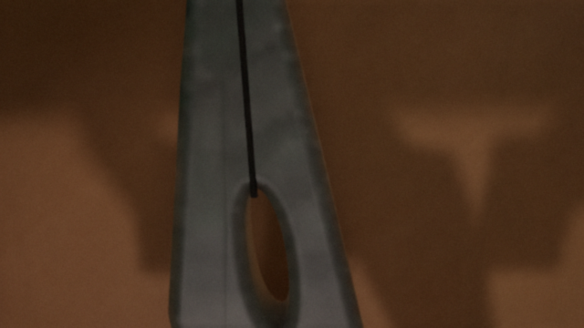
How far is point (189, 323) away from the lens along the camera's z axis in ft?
0.198

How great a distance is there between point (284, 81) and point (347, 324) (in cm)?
2.5

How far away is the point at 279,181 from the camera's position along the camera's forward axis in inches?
2.24

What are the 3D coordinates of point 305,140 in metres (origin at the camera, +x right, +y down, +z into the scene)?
(0.001, -0.002, 0.056)

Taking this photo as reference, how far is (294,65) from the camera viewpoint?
5.5cm

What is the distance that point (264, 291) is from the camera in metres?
0.065

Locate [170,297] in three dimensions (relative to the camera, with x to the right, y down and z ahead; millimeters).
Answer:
(-12, 13, 60)

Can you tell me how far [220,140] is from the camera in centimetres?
5.6

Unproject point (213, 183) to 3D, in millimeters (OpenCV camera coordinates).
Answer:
(-7, 2, 57)

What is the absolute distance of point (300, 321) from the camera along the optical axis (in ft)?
0.196

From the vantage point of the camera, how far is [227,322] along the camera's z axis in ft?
0.197

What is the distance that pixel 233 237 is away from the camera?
0.058 m

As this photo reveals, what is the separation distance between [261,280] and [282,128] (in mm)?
18

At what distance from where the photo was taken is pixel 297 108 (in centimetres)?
5.5

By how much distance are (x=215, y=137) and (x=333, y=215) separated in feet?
0.044

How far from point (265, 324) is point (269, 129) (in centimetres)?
2.0

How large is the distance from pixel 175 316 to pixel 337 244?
17mm
